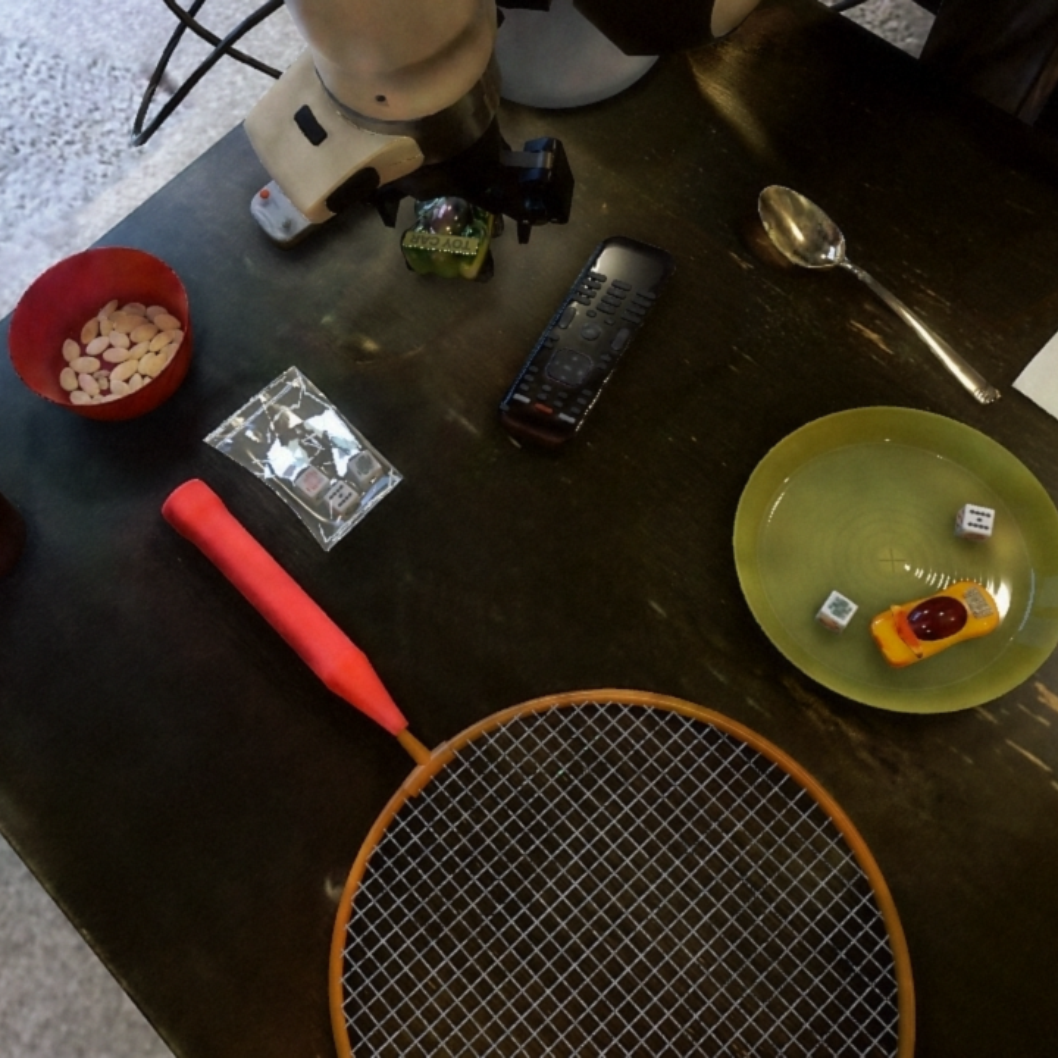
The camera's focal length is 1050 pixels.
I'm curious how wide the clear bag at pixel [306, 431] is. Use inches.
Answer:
2.6
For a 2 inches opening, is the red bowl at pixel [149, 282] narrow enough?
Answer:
no
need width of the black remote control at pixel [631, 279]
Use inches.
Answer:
2.1
